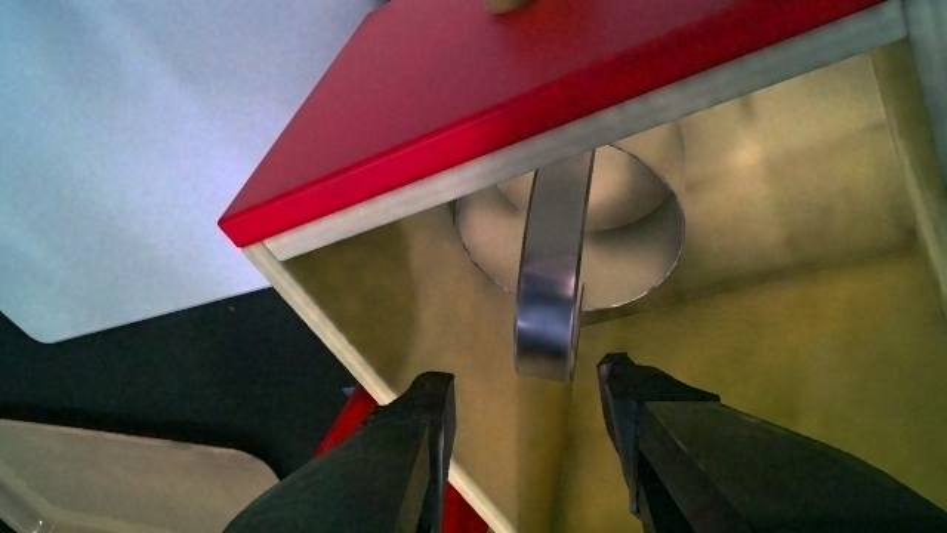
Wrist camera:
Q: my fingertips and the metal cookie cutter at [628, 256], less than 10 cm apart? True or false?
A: True
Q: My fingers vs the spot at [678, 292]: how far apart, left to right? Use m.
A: 0.055 m right
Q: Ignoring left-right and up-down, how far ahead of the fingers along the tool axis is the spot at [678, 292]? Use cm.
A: 8.0 cm
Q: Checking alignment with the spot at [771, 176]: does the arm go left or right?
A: Right
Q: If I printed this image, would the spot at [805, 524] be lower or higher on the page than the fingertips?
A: Lower
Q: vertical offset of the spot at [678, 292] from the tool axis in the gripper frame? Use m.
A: 0.025 m down
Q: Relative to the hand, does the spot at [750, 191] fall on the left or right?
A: Right
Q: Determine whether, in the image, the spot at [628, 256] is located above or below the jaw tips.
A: Above
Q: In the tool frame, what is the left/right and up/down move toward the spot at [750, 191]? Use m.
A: 0.066 m right / 0.013 m up
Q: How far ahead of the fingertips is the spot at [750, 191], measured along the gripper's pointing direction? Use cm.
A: 6.7 cm
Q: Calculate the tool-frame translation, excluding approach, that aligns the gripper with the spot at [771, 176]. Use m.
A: 0.070 m right / 0.018 m up
